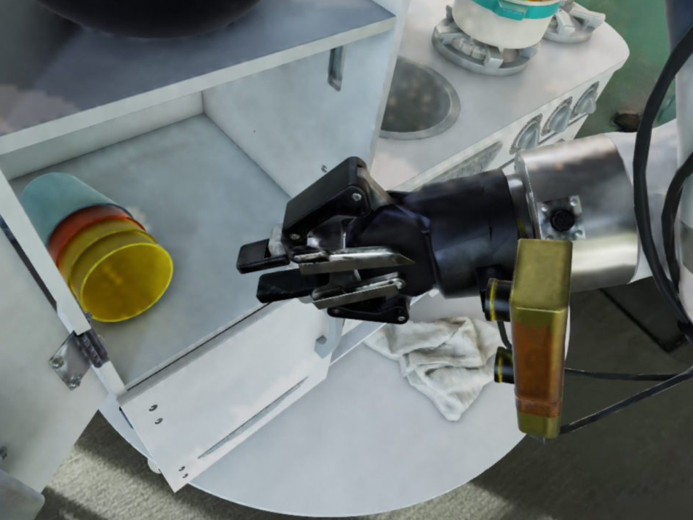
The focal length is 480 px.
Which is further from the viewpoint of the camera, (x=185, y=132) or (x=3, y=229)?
(x=3, y=229)

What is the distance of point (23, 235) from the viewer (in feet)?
0.76

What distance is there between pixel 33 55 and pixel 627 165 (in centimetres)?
29.4

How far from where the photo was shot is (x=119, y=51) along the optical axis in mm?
243

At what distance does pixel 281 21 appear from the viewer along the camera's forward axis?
284 millimetres

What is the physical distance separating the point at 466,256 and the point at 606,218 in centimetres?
7.1

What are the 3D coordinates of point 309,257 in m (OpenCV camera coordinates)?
(-0.022, -0.001, 0.295)

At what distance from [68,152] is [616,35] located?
0.76 meters

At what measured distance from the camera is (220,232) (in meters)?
0.49

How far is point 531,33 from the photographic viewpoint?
56.3 centimetres

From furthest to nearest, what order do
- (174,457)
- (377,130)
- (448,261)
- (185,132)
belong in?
(185,132) > (174,457) > (377,130) > (448,261)

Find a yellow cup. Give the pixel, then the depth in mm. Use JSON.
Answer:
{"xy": [116, 279], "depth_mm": 435}

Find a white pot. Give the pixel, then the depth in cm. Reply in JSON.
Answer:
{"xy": [478, 6], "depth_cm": 55.3}

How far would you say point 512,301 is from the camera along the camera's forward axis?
7.51 inches

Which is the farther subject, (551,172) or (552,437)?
(552,437)

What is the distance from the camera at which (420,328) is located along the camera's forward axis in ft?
2.74

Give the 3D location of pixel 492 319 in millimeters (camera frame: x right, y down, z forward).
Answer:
(67, 27, 219)

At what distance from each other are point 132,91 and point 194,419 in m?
0.37

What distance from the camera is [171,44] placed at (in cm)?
25.3
